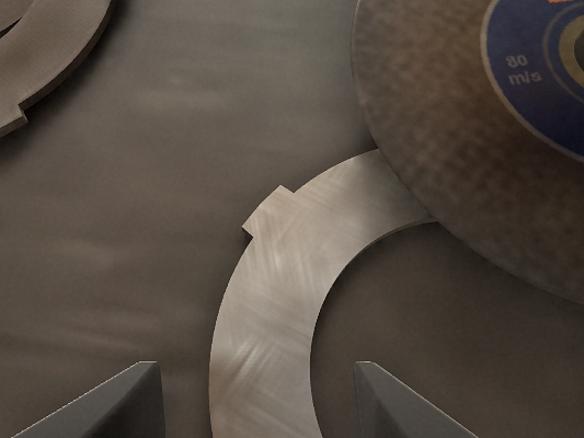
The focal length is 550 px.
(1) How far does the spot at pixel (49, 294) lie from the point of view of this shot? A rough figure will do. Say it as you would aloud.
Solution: Ten centimetres
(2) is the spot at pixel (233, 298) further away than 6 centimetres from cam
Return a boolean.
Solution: True
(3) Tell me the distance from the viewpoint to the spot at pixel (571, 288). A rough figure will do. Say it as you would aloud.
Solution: Nine centimetres
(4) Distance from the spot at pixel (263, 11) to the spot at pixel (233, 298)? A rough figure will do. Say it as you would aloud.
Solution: Seven centimetres
